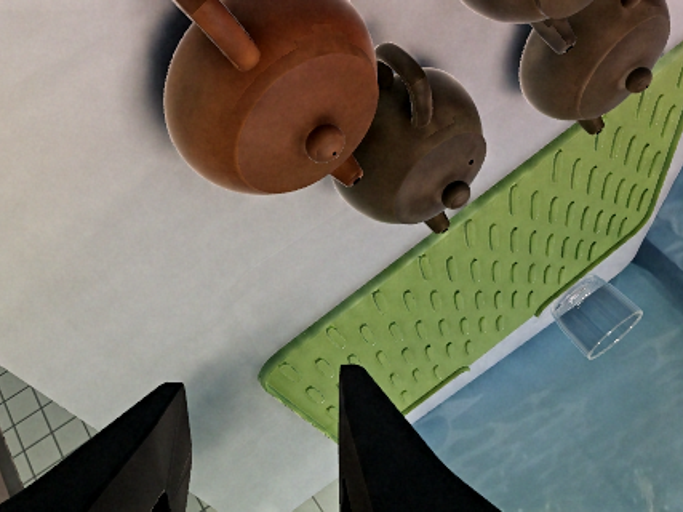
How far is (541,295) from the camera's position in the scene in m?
0.700

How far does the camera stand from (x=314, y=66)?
21.0 cm

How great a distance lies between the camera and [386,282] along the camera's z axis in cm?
45.7

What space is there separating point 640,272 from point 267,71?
0.759 metres

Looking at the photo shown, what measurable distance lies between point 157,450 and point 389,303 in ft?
1.353

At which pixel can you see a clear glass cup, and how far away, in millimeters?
(595, 304), 714 millimeters

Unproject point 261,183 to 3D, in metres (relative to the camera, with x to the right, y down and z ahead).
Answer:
(-0.028, -0.026, 0.235)

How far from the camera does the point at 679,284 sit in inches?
32.21

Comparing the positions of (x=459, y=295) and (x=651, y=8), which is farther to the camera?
(x=459, y=295)

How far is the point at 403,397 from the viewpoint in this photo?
0.665 metres

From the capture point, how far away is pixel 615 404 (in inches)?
30.94

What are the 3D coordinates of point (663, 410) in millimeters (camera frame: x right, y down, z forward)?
(366, 176, 776)

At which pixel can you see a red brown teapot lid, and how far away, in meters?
[279, 149], 0.224 meters

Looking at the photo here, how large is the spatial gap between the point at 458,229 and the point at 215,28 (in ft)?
1.007

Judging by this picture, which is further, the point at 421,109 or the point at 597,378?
the point at 597,378

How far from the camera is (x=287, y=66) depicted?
0.206 metres

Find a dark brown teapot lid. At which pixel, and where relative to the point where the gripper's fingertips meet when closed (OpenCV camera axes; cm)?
(632, 60), offset (15.2, -11.7, 23.6)

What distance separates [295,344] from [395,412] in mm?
369

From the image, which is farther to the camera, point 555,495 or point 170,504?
point 555,495

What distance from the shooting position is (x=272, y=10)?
0.677ft
